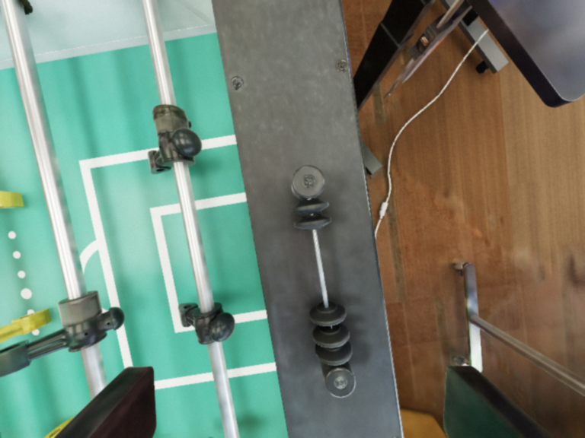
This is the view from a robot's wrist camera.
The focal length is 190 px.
The white cable at column 385, row 206 and the score bead at column 332, row 334 sit about 992 mm from each other.
From the lens, the white cable at column 385, row 206 is about 1021 mm away.
The distance between the lens and the foosball rod at column 179, row 144 is 192 mm.
Comparing the score bead at column 332, row 334 and pixel column 427, row 261, the more distant object is pixel column 427, row 261.
The range from the camera to pixel column 409, row 81 is 1001 mm.
Pixel column 277, row 212 has a depth from the camera of 181 mm.
